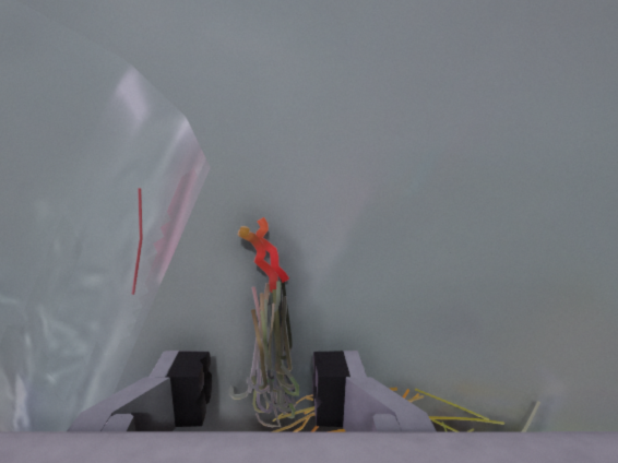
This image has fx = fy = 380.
the spot at (177, 70) forward separation from fingertips along the gripper's axis (millimeters):
7
the spot at (537, 357) sideways correction (millimeters; use signs: + is right):
+100
hand lateral shift for the spot at (579, 203) (millimeters; use signs: + is right):
+101
forward gap from the gripper tips along the gripper's axis to the spot at (579, 203) (millimeters):
6
in-plane offset from the gripper's centerline to the spot at (177, 70) (millimeters; positive means right and up):
(-23, +94)
the spot at (537, 357) approach depth from the gripper tips (millimeters):
7
